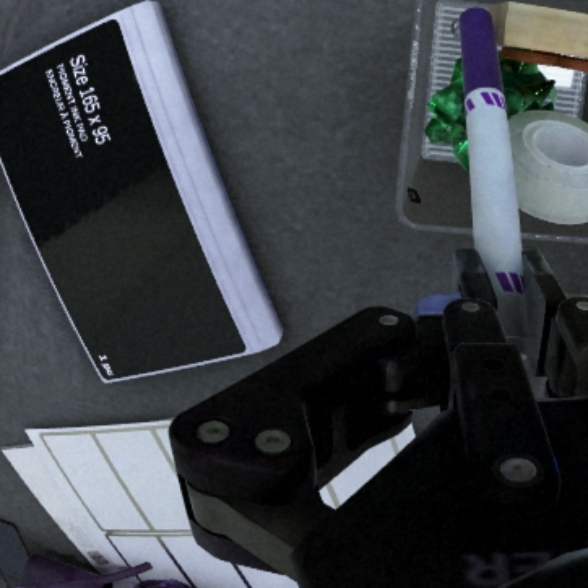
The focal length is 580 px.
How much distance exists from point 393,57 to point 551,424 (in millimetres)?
214

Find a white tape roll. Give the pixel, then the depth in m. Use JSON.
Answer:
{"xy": [564, 156], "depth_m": 0.227}

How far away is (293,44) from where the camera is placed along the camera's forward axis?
26.0cm

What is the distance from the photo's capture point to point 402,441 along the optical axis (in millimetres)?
346

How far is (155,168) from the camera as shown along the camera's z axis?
281mm

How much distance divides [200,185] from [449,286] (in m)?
0.14

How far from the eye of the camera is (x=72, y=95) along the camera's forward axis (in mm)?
272

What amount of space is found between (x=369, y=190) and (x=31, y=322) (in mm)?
239

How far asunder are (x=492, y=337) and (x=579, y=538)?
51 mm

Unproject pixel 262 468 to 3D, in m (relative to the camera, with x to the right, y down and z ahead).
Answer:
(-0.005, 0.026, 0.083)

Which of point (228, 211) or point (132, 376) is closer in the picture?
point (228, 211)

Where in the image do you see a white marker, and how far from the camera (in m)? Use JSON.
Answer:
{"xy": [488, 223], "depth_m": 0.158}

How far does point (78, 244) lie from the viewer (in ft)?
1.01

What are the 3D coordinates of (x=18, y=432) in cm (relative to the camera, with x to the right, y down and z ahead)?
(-21.4, 11.5, 41.7)

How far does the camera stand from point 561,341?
121 millimetres

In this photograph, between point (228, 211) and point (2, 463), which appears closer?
point (228, 211)

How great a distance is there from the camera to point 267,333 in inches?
12.43

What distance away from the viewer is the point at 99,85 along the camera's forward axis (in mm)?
267

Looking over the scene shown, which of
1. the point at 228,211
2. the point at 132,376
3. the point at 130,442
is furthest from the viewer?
the point at 130,442
